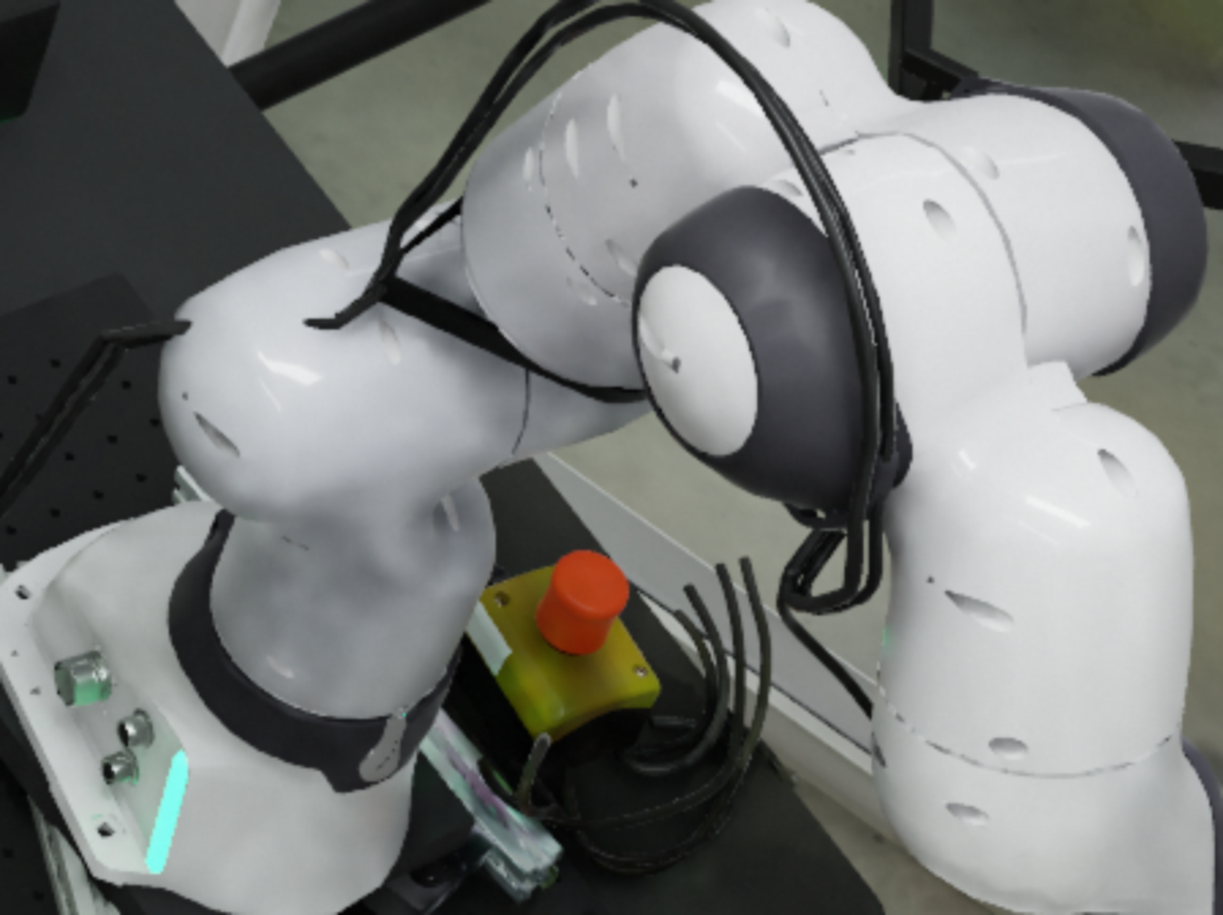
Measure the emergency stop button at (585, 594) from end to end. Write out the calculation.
Actual size ≈ 5.0 cm
Edge pixels: (558, 650), (605, 556)
Size in pixels = √((605 - 558)² + (650 - 556)²) = 105 px
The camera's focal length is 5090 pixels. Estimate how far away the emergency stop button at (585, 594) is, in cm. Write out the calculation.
Distance from the camera = focal length × actual size / size in pixels = 5090 × 5.0 / 105 = 242.4 cm
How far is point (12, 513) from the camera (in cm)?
243.6
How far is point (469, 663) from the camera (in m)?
2.458
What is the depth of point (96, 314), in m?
2.526
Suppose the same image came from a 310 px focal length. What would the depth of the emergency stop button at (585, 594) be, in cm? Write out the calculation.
Distance from the camera = focal length × actual size / size in pixels = 310 × 5.0 / 105 = 14.8 cm
